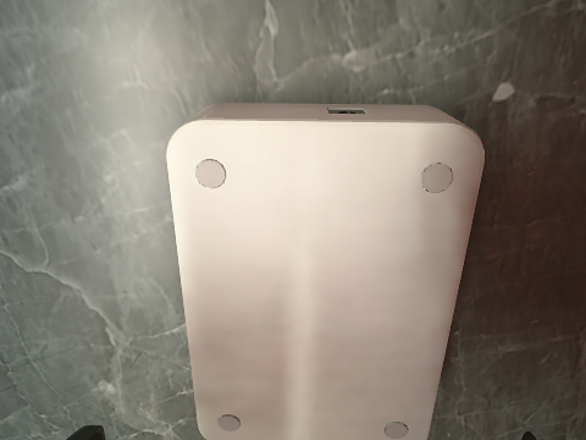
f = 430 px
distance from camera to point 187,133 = 9.2 cm
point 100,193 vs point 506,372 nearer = point 100,193
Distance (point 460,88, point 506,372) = 9.7 cm
